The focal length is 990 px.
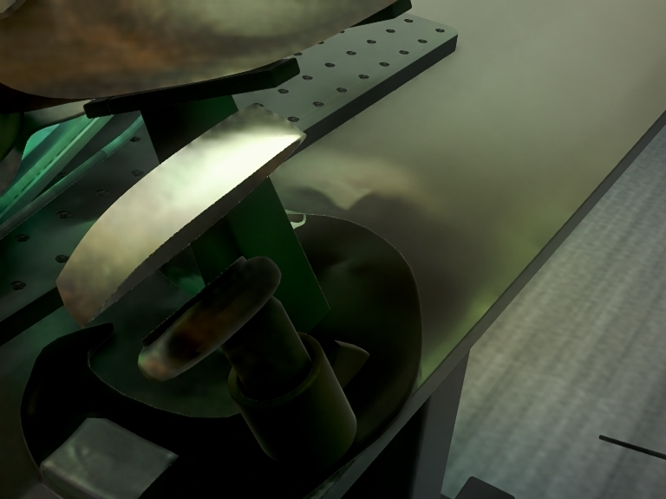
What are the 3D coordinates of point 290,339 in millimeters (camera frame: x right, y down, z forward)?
(-15, 30, 337)

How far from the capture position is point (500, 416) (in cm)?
161.5

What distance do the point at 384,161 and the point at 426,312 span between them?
0.136 m

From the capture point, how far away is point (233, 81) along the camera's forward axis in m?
0.296

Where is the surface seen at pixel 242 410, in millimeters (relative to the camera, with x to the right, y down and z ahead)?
(-31, 56, 343)

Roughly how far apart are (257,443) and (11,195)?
18.6 cm

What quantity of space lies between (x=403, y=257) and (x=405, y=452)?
0.378 meters

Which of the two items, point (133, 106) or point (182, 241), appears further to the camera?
point (182, 241)

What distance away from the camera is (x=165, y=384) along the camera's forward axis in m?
0.396

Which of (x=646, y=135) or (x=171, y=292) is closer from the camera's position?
(x=171, y=292)

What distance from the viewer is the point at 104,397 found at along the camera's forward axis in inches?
14.86

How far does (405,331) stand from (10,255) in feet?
0.581

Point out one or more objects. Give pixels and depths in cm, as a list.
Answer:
- curved band [159, 222]: 26.7 cm

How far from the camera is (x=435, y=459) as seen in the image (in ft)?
2.821

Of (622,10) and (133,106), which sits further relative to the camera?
(622,10)

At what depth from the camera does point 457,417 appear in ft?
5.262

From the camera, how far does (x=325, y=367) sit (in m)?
0.345

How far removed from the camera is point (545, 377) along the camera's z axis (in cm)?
170.3
